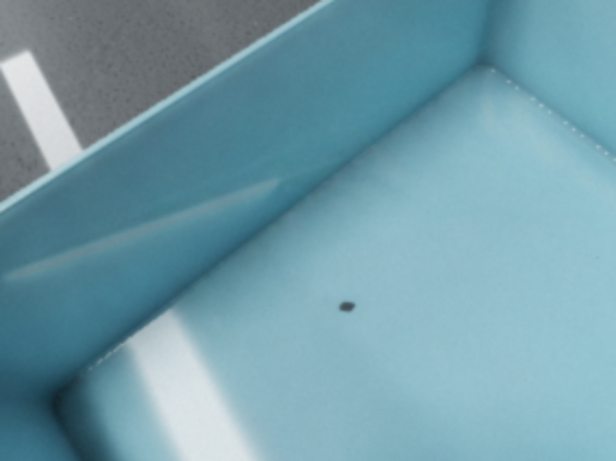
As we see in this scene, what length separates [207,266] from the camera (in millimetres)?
231

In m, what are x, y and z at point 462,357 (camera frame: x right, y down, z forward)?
(0.075, 0.060, 0.199)

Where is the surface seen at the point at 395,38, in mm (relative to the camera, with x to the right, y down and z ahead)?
(43, -88, 204)

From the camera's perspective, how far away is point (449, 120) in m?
0.26

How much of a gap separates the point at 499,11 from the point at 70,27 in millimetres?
280

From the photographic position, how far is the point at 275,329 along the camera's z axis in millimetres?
218

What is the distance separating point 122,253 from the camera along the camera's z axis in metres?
0.19

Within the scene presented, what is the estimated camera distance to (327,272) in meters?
0.23

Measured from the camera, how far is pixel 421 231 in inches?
9.01

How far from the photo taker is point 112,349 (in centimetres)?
22.5

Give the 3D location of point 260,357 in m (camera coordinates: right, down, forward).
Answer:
(-0.019, 0.060, 0.213)

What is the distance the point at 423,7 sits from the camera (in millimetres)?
203

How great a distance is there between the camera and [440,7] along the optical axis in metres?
0.21
